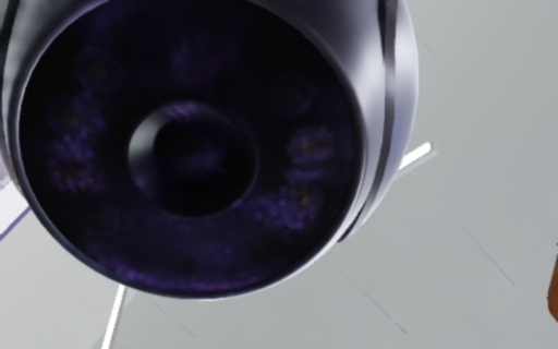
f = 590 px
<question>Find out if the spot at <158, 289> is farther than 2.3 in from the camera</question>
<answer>yes</answer>
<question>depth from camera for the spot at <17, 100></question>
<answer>10.7 cm</answer>
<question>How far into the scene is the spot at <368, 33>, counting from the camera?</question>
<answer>11.6 cm</answer>
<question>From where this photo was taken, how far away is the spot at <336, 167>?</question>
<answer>11.6 cm</answer>
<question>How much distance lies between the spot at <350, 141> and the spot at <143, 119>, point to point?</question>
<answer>3.9 cm</answer>
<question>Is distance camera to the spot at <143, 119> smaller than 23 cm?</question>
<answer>yes</answer>
